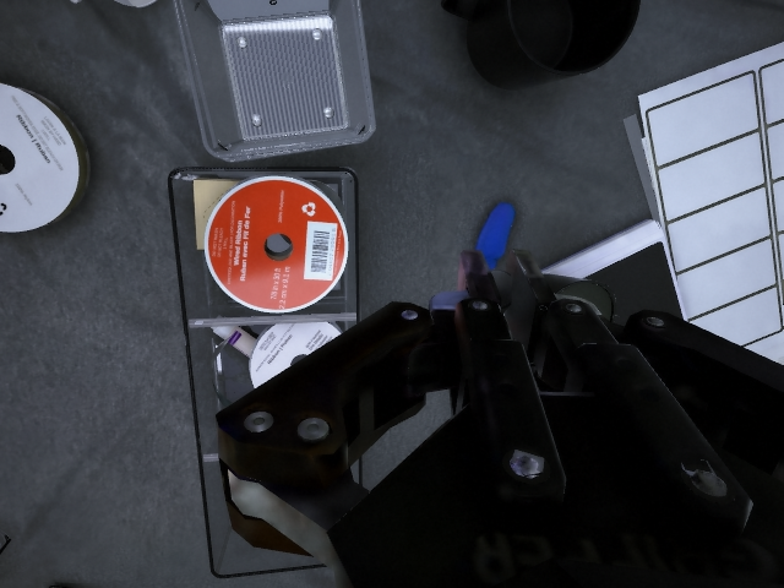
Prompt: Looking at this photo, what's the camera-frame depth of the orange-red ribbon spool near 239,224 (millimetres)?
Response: 342 millimetres

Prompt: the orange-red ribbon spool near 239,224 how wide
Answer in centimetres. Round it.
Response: 10 centimetres

